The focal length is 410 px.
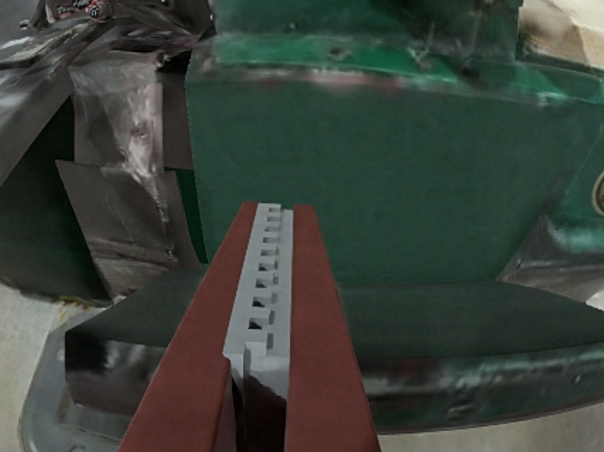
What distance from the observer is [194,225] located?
0.692ft

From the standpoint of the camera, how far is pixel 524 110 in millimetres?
103

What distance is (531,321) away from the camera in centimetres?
8.5

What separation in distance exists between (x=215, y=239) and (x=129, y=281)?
0.149 feet

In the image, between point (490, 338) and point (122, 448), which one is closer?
point (122, 448)

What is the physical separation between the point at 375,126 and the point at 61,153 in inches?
3.87

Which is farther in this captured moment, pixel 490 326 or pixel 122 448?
pixel 490 326

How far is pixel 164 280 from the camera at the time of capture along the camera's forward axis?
0.405ft

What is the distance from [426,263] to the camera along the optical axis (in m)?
0.154

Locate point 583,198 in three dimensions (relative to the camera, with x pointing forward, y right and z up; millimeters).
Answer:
(129, 105, 7)

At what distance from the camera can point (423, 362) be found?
0.065m

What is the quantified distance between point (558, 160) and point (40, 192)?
0.173 metres

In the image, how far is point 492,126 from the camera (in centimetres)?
10.7

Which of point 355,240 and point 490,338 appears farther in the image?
point 355,240

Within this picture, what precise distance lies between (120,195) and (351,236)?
0.078 metres

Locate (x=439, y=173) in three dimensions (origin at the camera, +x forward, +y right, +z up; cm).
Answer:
(12.1, 4.2, 1.6)

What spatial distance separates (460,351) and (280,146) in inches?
2.89

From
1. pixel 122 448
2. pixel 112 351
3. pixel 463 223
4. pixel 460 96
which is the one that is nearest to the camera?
pixel 122 448

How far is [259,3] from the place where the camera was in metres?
0.102

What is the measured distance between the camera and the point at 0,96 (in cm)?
8.6

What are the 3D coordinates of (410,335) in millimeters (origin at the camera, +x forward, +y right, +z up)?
(78, 21, -22)

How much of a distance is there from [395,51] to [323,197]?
50 millimetres

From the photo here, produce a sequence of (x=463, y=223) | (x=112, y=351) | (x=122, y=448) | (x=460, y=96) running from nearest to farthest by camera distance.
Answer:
(x=122, y=448)
(x=112, y=351)
(x=460, y=96)
(x=463, y=223)
